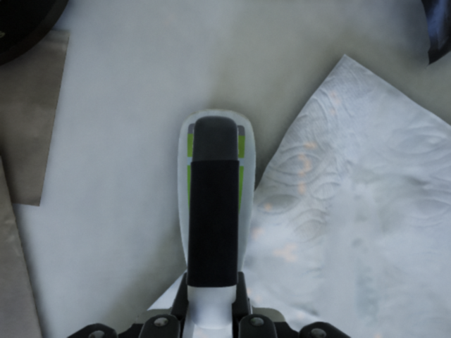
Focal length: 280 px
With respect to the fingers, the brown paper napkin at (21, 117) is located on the left.
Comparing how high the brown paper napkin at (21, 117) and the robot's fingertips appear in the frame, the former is higher.
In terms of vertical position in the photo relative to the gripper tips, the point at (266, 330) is further down.
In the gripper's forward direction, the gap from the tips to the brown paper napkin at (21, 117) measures 2 inches.
